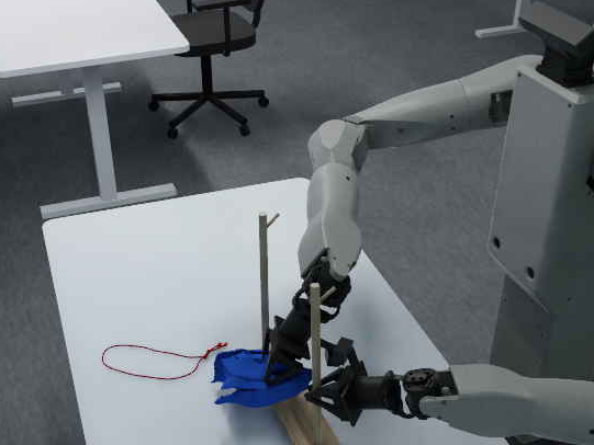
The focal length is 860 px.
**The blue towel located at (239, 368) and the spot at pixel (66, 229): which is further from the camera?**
the spot at pixel (66, 229)

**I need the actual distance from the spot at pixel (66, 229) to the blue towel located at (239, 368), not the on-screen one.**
roughly 0.89m

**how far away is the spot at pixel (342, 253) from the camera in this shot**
roughly 1.54m

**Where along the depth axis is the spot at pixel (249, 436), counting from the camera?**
roughly 1.62m

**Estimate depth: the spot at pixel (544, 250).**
roughly 1.70m

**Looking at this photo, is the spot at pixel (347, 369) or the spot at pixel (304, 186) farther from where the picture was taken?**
the spot at pixel (304, 186)

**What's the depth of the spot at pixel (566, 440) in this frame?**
roughly 1.41m

